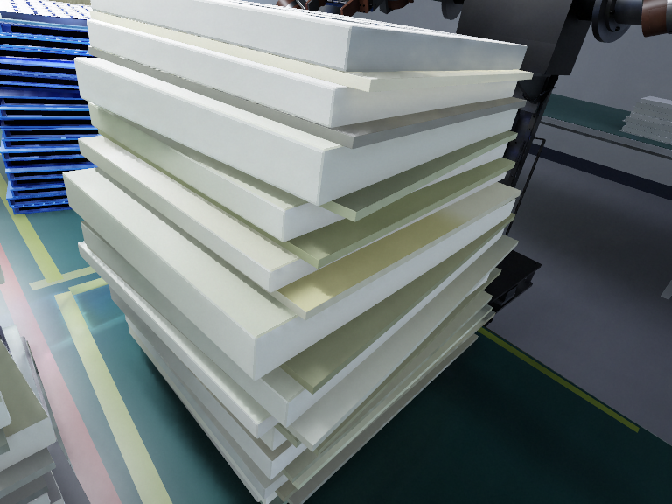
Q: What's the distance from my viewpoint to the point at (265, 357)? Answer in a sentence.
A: The distance between the lens and the point at (265, 357) is 19.6 cm.
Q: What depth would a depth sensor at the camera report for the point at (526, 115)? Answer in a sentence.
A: The z-distance from the camera to the point at (526, 115) is 136.0 cm.
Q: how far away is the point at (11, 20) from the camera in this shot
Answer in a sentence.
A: The z-distance from the camera to the point at (11, 20) is 54.1 cm.
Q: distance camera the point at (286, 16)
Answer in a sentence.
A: The point at (286, 16) sits 19.6 cm from the camera.
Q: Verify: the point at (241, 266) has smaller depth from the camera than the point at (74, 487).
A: yes
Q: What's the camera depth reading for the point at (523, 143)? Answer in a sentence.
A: The z-distance from the camera to the point at (523, 143) is 135.7 cm.
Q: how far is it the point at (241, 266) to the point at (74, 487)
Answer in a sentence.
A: The Euclidean distance from the point at (241, 266) to the point at (74, 487) measures 20.6 cm.
